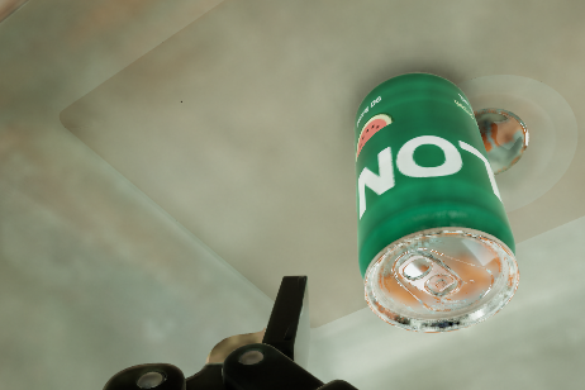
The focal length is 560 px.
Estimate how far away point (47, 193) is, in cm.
27.8
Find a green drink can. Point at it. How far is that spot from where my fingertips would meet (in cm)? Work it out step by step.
Where the fingertips would meet: at (452, 282), depth ≈ 17.2 cm
Green drink can: at (460, 243), depth ≈ 18.3 cm
Forward = object depth - fingertip depth = 18.3 - 17.2 = 1.1 cm
Right of the fingertips ≈ 0.4 cm
Down from the fingertips ≈ -1.1 cm
Distance = √(forward² + right² + down²) = √(1.1² + 0.4² + (-1.1)²) = 1.6 cm
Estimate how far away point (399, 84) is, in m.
0.242
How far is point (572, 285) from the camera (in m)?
0.334
